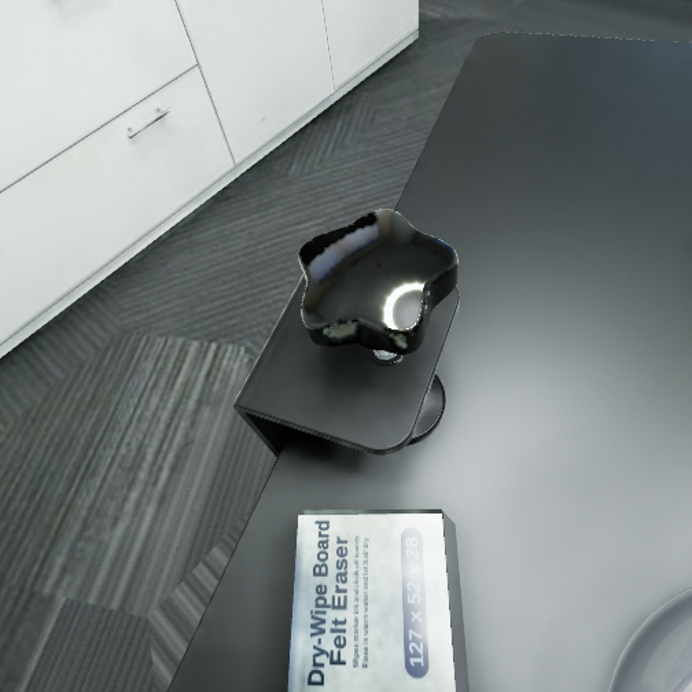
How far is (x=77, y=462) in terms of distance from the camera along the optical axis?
3.737 feet

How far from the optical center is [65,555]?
3.375ft

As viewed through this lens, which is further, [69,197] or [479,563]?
[69,197]

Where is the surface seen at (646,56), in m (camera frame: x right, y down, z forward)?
(0.190, -0.183, 0.321)

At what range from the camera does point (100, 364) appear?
1.278m

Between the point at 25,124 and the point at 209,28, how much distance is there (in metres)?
0.515

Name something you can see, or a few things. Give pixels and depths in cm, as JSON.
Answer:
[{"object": "black table clamp", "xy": [386, 345], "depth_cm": 13.8}, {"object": "clear safety glasses", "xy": [670, 667], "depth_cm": 13.2}]

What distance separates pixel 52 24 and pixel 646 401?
128.9 centimetres

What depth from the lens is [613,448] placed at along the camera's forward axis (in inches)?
7.75

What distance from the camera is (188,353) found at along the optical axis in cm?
126.3

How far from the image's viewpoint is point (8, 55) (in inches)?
39.41

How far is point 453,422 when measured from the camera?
0.211m

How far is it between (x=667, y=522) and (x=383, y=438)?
111mm

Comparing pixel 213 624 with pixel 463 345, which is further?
pixel 463 345

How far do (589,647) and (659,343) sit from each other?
0.417ft

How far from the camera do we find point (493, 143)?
11.76 inches

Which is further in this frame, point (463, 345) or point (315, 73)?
point (315, 73)

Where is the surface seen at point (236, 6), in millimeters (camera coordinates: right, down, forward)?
(-282, -876, 1303)
